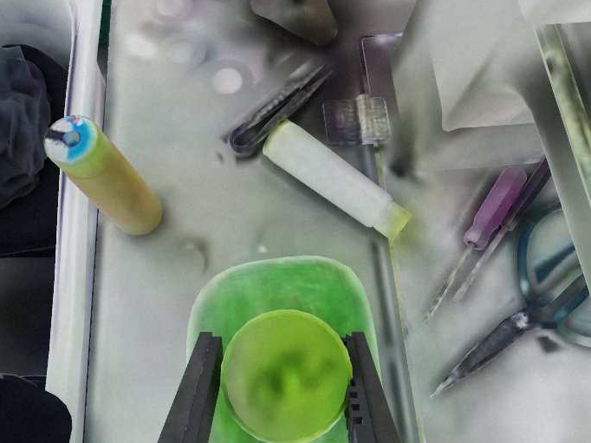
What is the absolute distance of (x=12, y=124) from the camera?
450 mm

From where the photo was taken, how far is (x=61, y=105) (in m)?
0.513

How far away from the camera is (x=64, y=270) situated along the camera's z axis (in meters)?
0.347

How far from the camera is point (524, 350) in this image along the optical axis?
12.99 inches

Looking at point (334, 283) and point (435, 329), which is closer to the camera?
point (334, 283)

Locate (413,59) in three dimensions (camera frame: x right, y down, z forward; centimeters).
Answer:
(9.4, -13.0, 36.0)

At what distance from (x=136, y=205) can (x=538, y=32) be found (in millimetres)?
252

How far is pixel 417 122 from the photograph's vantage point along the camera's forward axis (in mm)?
360

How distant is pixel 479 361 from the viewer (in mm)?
320

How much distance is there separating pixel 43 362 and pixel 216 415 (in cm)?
55.1

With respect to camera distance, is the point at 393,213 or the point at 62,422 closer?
the point at 62,422

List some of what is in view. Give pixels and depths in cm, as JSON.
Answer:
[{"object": "teal handled scissors", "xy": [475, 356], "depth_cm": 32.0}, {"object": "tan thread spool", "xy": [96, 161], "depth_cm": 24.8}, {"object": "white tube", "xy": [351, 188], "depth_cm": 33.5}]

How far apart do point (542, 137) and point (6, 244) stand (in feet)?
1.675

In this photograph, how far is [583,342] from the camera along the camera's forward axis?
32.5 cm

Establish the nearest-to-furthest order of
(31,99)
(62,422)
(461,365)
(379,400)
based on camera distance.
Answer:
(379,400) < (62,422) < (461,365) < (31,99)

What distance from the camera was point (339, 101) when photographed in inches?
15.39

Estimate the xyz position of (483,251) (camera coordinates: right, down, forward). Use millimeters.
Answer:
(146, 24, 353)

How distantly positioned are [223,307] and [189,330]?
27 millimetres
